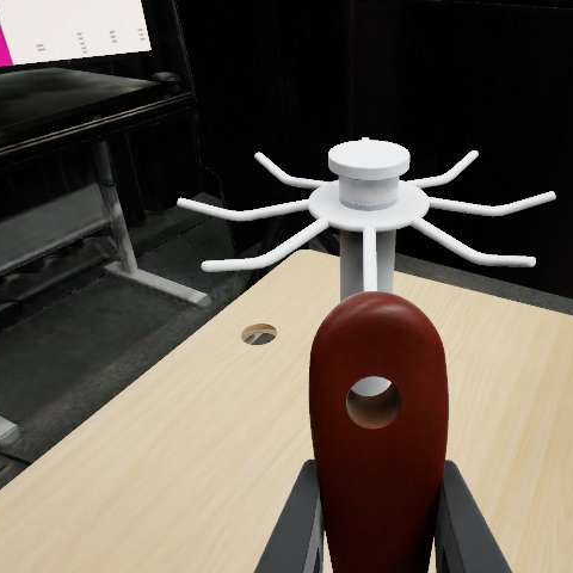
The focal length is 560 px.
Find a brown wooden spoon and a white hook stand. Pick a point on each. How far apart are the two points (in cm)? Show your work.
Brown wooden spoon: pixel (365, 522), depth ~ 10.2 cm
White hook stand: pixel (358, 191), depth ~ 16.9 cm
Gap in the image plane ~ 7.2 cm
Depth gap = 16.9 - 10.2 = 6.7 cm
Straight-line distance = sqrt(gap in the image plane**2 + depth gap**2) = sqrt(7.2**2 + 6.7**2) = 9.8 cm
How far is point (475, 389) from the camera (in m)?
0.699
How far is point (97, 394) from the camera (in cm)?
156.5
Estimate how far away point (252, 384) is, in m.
0.703
